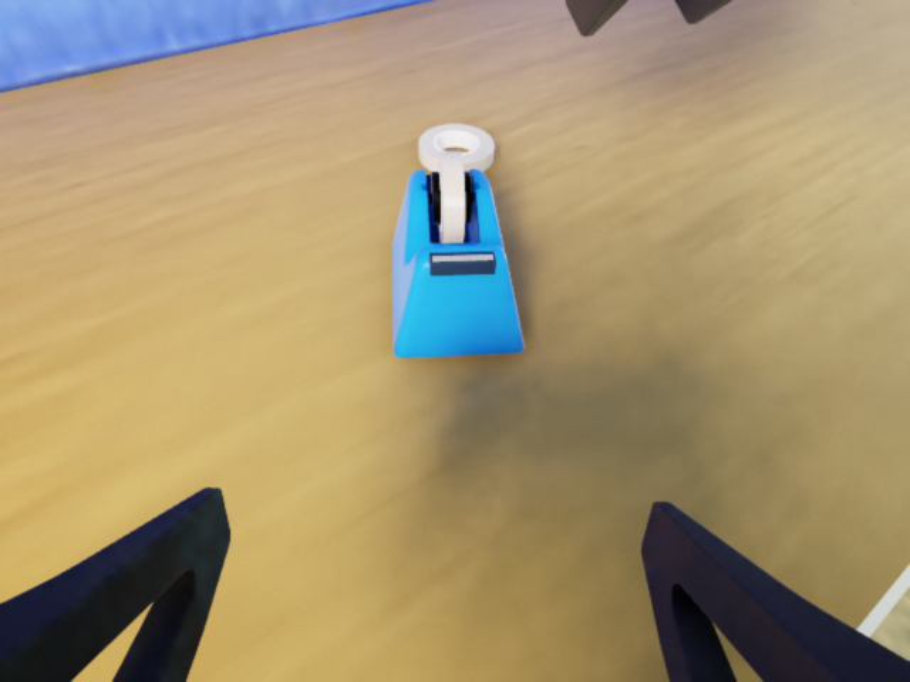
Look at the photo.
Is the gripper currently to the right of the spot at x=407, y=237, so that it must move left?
Yes.
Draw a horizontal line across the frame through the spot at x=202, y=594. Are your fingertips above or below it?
Above.
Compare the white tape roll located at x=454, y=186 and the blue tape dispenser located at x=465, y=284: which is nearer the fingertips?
blue tape dispenser
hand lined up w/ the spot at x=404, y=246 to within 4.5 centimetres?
Yes.
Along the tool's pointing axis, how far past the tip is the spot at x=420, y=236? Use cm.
15.8
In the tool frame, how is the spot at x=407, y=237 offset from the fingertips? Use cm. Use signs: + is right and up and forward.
(-2.0, +1.0, +16.1)
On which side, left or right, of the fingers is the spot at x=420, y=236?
left
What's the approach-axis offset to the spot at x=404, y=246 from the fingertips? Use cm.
16.1
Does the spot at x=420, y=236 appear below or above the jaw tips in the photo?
Above.
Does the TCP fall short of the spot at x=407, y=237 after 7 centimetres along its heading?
Yes.
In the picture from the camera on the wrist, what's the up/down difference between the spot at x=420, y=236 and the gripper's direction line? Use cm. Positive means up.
+1.1
